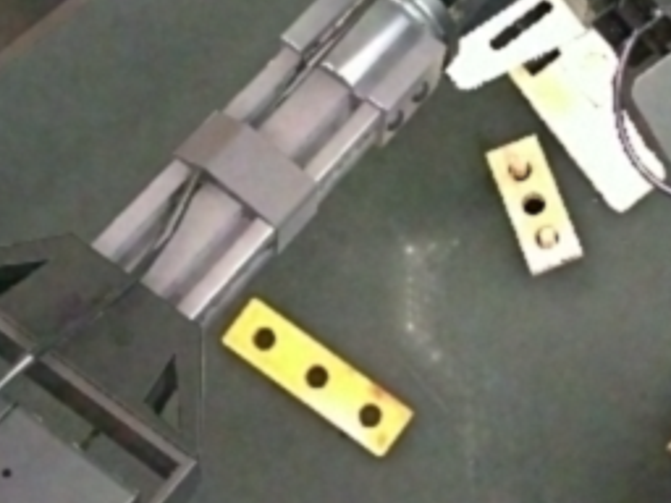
Give me the width of the wooden block near [520, 189], please.
A. 6.1 centimeters
B. 1.3 centimeters
C. 2.9 centimeters
D. 13.0 centimeters
C.
I'd like the distance from the camera to the wooden block near [520, 189].
A. 158.6 centimeters
B. 85.0 centimeters
B.
what length is the wooden block near [520, 189]
A. 22.7 centimeters
B. 41.4 centimeters
C. 12.5 centimeters
D. 6.9 centimeters
D.
